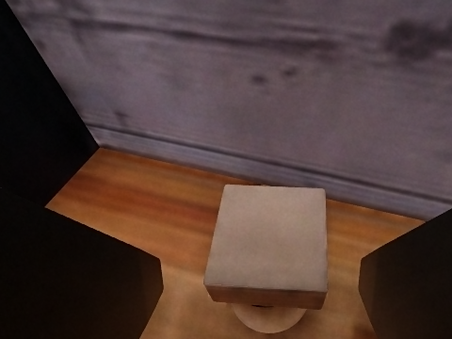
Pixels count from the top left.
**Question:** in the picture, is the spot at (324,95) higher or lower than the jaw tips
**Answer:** higher

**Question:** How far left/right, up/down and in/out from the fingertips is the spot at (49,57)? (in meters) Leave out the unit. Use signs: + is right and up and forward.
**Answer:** (-0.078, 0.064, 0.039)

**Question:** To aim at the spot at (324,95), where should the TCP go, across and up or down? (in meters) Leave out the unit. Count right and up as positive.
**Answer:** (0.019, 0.053)

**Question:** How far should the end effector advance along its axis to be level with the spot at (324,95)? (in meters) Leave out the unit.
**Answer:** 0.012

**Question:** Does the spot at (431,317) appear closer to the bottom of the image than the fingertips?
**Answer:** yes

